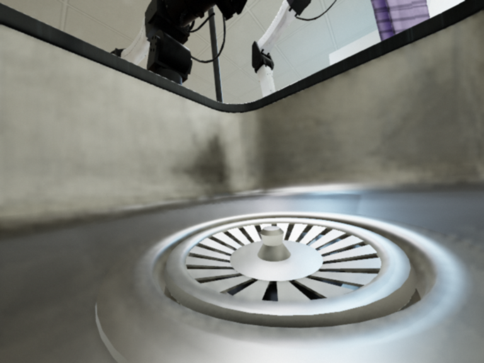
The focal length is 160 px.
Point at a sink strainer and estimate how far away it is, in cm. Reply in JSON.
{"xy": [374, 297], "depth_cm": 3.6}
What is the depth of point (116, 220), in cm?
14.9
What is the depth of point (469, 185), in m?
0.161
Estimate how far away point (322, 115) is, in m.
0.269
